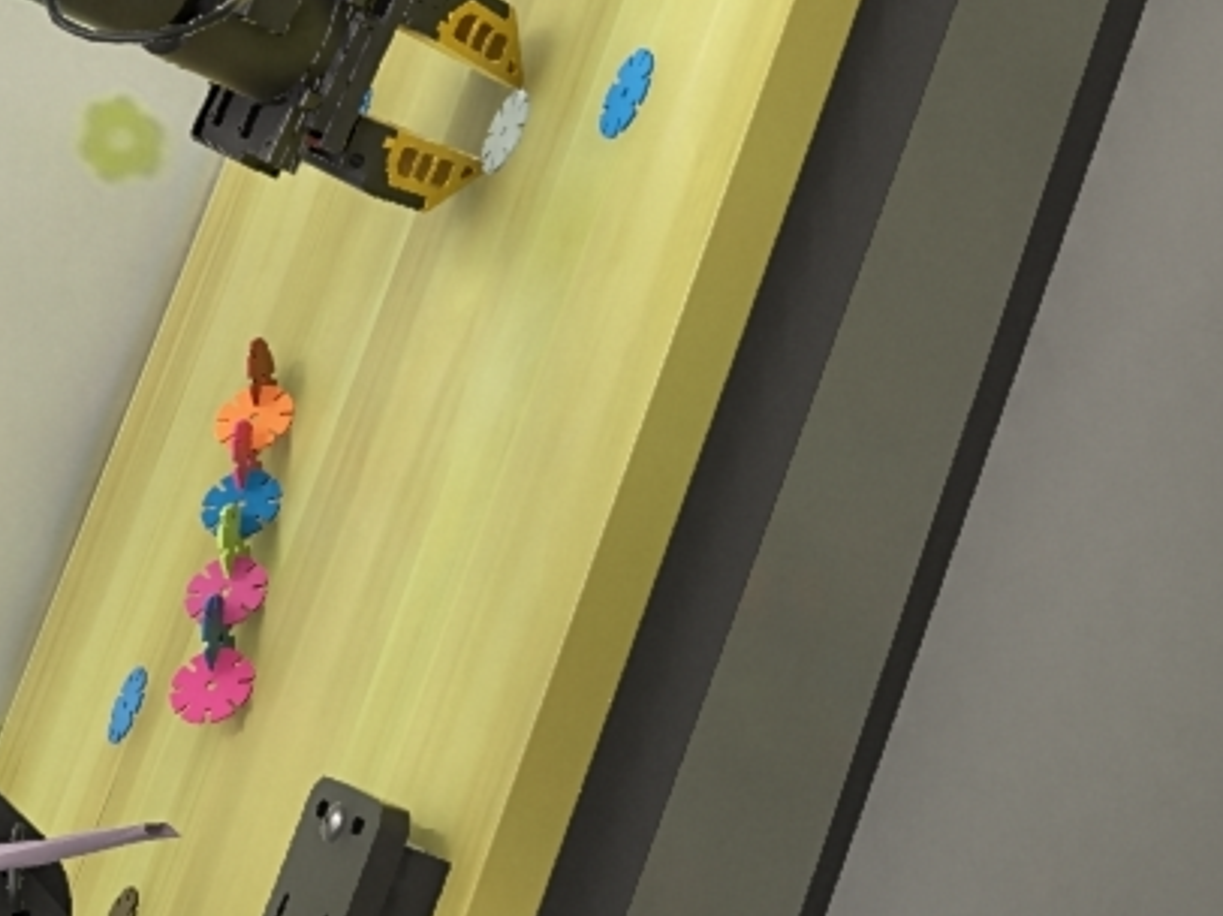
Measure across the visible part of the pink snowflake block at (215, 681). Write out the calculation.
Real size ~ 3.3 cm
Edges: (181, 716), (243, 654)
Apparent size = sqrt((243 - 181)**2 + (716 - 654)**2) = 88 px
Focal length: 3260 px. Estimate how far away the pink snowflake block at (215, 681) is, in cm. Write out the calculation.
Depth = focal length * real size / apparent size = 3260 * 3.3 / 88 = 122.2 cm
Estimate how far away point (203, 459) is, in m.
1.389
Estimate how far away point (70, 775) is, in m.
1.374
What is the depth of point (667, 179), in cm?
104.1
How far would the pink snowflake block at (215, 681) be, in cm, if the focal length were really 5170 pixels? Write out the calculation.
Depth = focal length * real size / apparent size = 5170 * 3.3 / 88 = 193.9 cm
